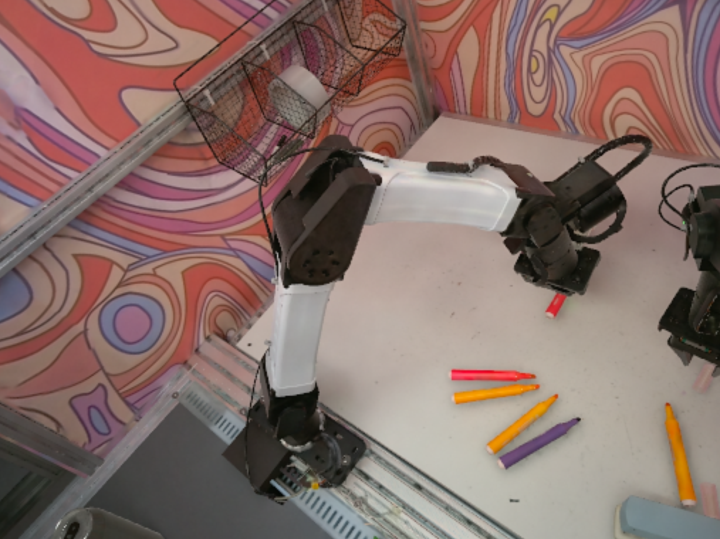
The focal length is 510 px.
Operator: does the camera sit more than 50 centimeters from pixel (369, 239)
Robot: yes
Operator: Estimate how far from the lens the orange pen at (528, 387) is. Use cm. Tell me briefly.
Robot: Around 70.2 centimeters.
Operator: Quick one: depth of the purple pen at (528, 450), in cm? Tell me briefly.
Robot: Estimated at 64.8 centimeters.
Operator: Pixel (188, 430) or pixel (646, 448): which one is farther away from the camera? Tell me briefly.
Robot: Pixel (188, 430), it's more distant.
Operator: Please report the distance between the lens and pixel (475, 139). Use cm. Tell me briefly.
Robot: It's about 109.8 centimeters away.
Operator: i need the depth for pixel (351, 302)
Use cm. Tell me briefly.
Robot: The camera is 91.6 centimeters from pixel (351, 302).
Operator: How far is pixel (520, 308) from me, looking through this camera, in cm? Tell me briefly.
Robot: Approximately 79.9 centimeters.
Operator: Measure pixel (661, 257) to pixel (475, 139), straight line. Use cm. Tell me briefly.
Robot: I get 46.8 centimeters.
